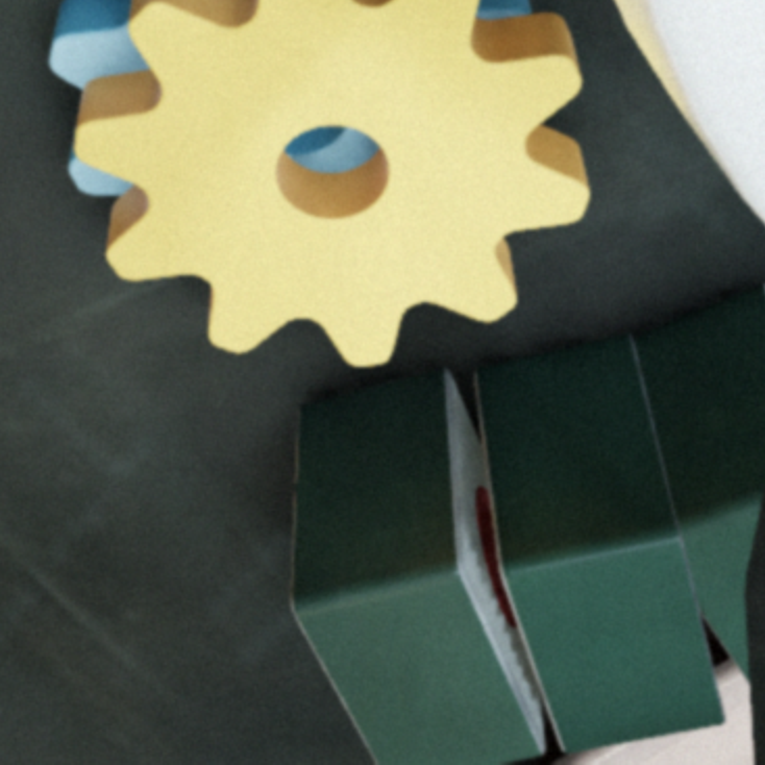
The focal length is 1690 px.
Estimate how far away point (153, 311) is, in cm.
21.8
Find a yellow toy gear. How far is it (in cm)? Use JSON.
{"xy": [363, 230], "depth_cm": 18.5}
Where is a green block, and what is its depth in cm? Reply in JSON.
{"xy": [630, 665], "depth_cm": 20.4}
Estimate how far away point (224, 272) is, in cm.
18.9
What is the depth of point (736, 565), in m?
0.194
